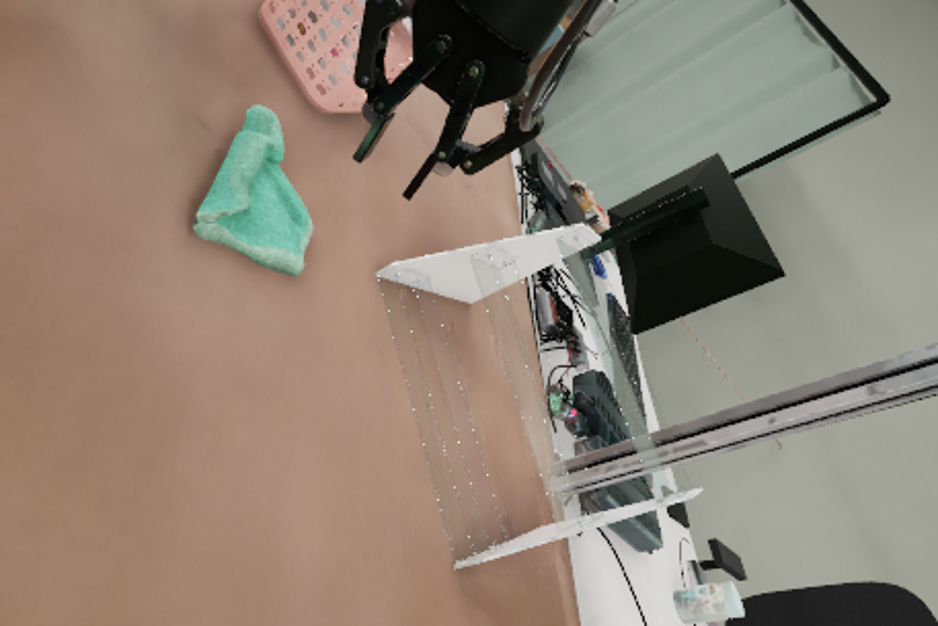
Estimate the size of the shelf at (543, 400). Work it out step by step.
Physical size: about 35.6 cm
Opposite edges: (500, 240), (580, 533)
Size in the image = sqrt((580 - 500)^2 + (533 - 240)^2) = 304 px
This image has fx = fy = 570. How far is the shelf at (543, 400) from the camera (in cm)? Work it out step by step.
Depth = focal length * physical size / size in the image = 570 * 35.6 / 304 = 66.8 cm
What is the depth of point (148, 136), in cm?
49.2
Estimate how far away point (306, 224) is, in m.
0.591
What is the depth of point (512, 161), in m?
1.416
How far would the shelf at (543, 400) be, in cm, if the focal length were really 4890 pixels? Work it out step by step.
Depth = focal length * physical size / size in the image = 4890 * 35.6 / 304 = 572.6 cm
